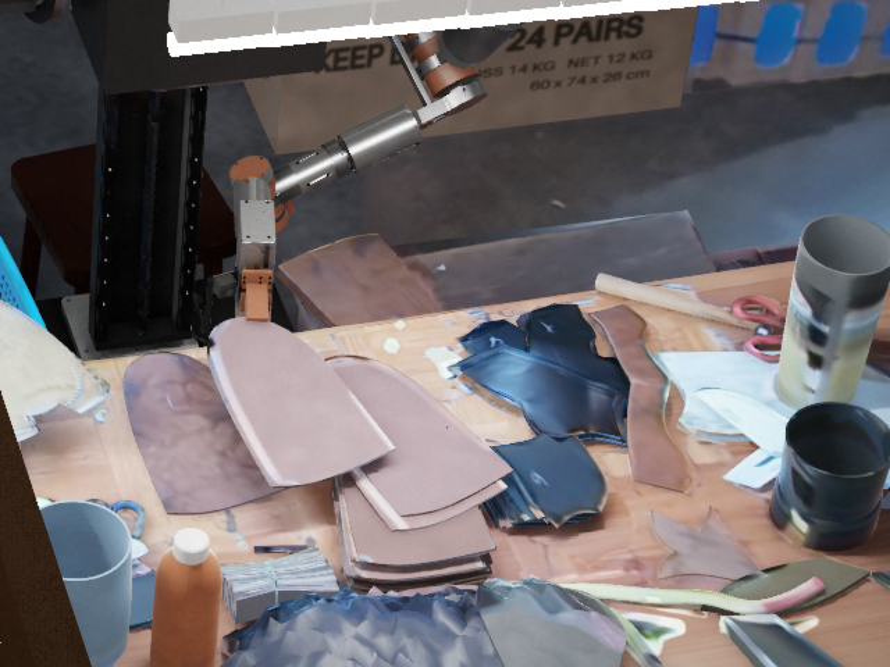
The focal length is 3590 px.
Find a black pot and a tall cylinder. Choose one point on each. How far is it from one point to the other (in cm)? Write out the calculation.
Black pot: at (830, 449), depth: about 447.2 cm
Tall cylinder: at (844, 284), depth: about 442.2 cm
Offset across the image: about 20.6 cm
Depth offset = 447.2 - 442.2 = 5.0 cm
Total distance = sqrt(offset across the image^2 + depth offset^2) = sqrt(20.6^2 + 5.0^2) = 21.2 cm
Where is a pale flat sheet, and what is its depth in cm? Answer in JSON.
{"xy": [684, 371], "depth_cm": 462.1}
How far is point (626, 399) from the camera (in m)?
4.558
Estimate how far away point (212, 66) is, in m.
4.446
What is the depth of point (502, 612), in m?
4.188
